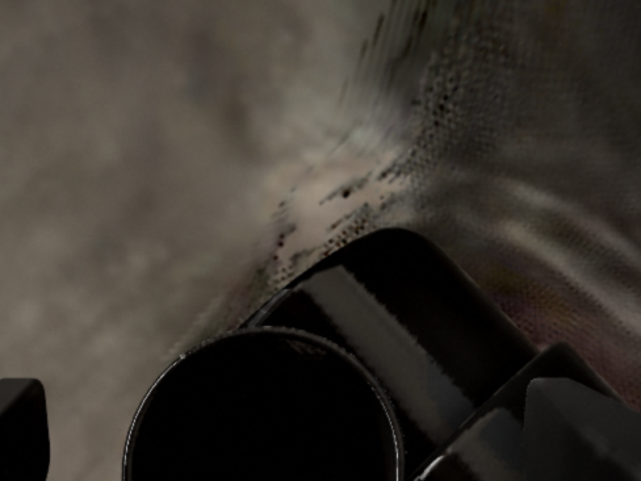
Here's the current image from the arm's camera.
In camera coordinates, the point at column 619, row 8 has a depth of seventeen centimetres.
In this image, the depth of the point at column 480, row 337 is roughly fourteen centimetres.
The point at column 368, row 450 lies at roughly twelve centimetres from the camera.
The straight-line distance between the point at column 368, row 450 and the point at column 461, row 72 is ten centimetres.
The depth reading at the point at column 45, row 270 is nineteen centimetres.
